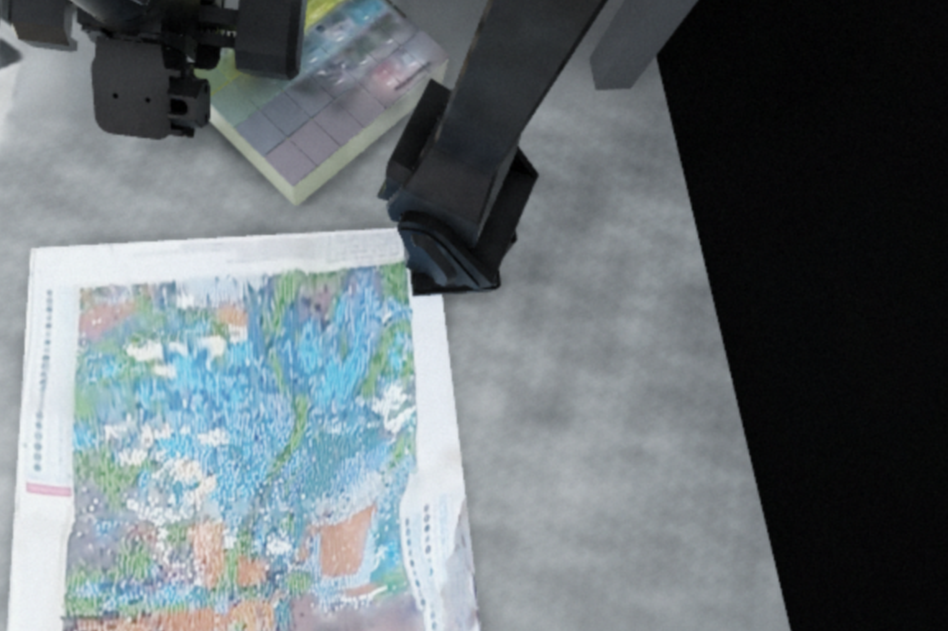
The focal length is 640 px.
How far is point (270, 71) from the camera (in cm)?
41.9
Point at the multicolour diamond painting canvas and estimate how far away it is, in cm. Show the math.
Location: (202, 590)
Endpoints: (11, 565), (466, 512)
Size in pixels = √((466 - 11)² + (565 - 512)²) = 458 px
Physical size ≈ 30.0 cm
Depth = focal length · physical size / size in pixels = 640 · 30.0 / 458 = 41.9 cm
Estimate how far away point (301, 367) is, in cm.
46.3
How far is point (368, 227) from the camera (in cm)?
50.3
